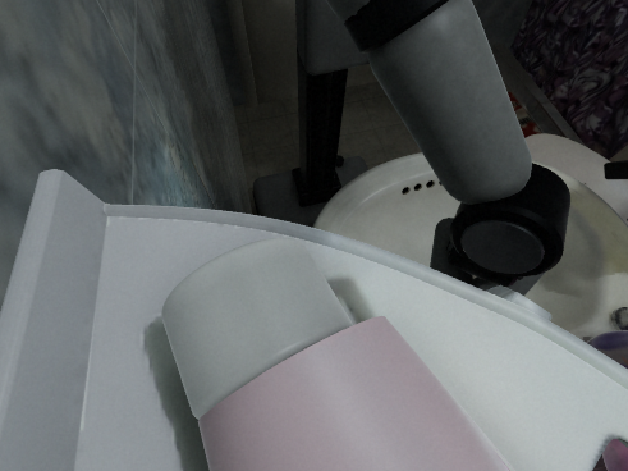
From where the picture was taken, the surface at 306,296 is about sixty-nine millimetres away.
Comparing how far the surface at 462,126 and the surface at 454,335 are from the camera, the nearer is the surface at 454,335.
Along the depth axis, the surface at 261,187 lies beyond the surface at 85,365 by one thousand two hundred forty-six millimetres.
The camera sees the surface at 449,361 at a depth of one hundred five millimetres.
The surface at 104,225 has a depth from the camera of one hundred eighteen millimetres.
